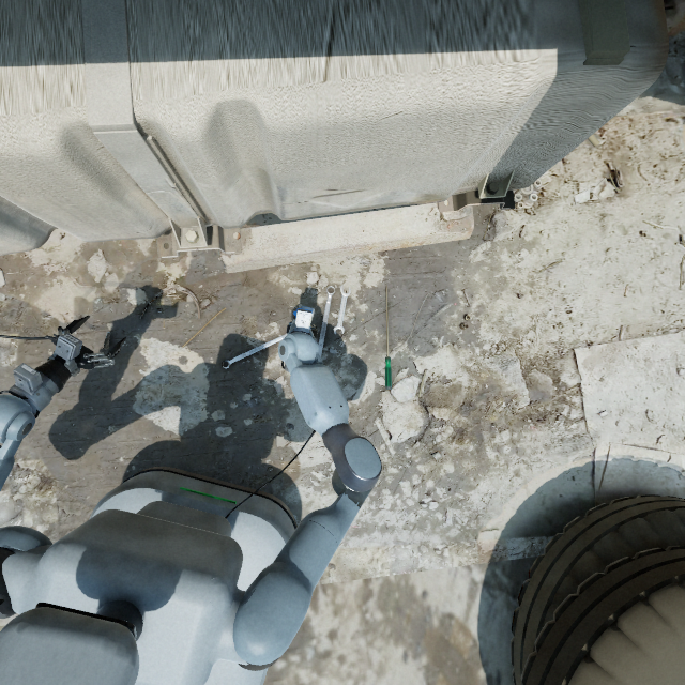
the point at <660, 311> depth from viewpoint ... 164 cm.
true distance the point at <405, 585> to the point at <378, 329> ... 85 cm.
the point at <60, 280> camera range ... 149 cm.
